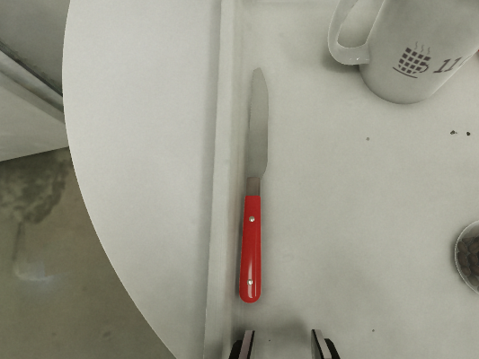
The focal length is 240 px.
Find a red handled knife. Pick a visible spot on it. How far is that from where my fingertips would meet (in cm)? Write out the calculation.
Where the fingertips would meet: pixel (283, 338), depth ≈ 17.6 cm
Red handled knife: pixel (253, 181), depth ≈ 20.2 cm
Ahead = object depth − fingertip depth = 20.2 − 17.6 = 2.6 cm
Right of the fingertips ≈ -2.4 cm
Down from the fingertips ≈ -12.0 cm
Straight-line distance = √(ahead² + right² + down²) = √(2.6² + (-2.4)² + (-12.0)²) = 12.5 cm
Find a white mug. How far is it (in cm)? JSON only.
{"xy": [433, 2], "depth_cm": 14.0}
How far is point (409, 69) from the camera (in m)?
0.184
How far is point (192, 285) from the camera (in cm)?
20.1
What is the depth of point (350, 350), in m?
0.187
